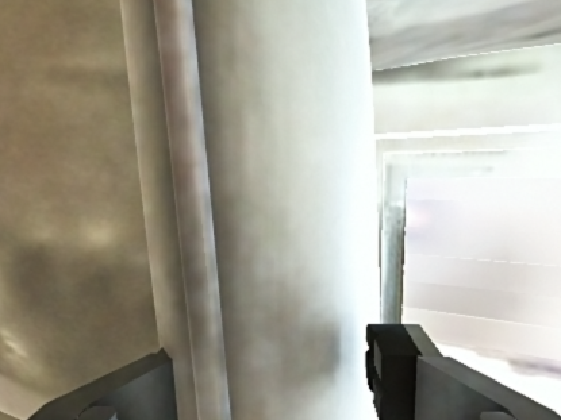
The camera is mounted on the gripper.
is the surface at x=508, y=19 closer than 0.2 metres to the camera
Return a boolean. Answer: false
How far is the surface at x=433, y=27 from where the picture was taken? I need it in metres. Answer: It's about 0.362 metres away.
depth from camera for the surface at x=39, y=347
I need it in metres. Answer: 0.239 metres.
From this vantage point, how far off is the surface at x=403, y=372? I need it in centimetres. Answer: 6.6 centimetres from the camera.
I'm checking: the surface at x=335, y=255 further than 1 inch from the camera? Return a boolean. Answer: true
